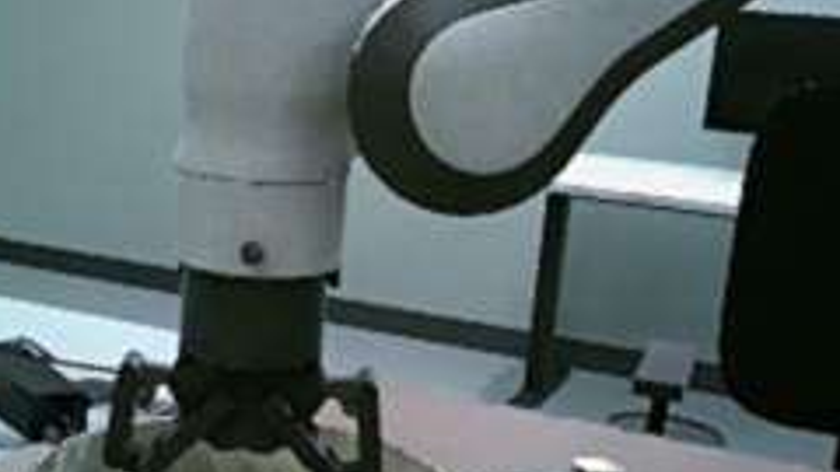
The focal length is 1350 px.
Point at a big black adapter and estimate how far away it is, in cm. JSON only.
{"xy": [43, 400], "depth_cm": 136.9}
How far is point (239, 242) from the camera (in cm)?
64.8
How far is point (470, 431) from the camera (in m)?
1.512
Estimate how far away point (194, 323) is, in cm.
67.9
